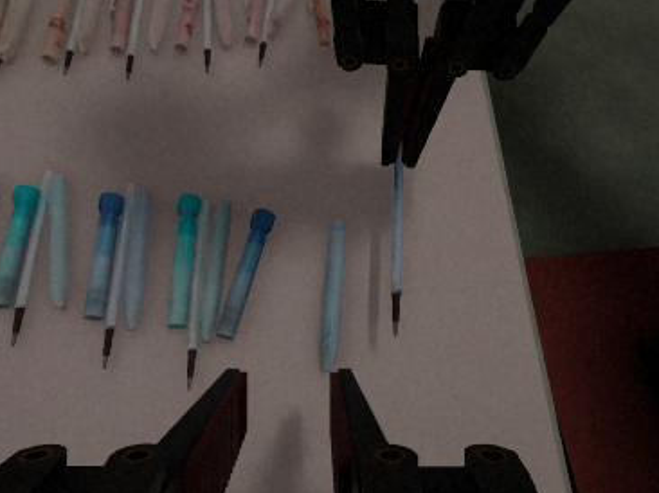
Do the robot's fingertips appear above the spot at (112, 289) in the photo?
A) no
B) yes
A) no

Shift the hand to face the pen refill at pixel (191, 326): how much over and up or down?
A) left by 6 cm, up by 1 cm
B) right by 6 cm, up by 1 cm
A) left by 6 cm, up by 1 cm

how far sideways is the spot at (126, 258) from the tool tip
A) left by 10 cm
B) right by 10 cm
A) left by 10 cm

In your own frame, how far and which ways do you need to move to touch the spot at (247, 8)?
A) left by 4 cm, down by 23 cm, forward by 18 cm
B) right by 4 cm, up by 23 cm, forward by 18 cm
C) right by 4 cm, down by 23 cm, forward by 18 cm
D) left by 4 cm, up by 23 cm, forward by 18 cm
D) left by 4 cm, up by 23 cm, forward by 18 cm

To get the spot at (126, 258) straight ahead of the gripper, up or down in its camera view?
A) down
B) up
B) up

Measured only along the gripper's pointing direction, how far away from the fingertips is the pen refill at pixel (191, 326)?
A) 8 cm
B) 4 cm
A) 8 cm

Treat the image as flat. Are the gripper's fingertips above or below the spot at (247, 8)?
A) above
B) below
B) below

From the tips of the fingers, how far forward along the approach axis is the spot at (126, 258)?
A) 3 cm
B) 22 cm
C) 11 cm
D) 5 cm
C) 11 cm

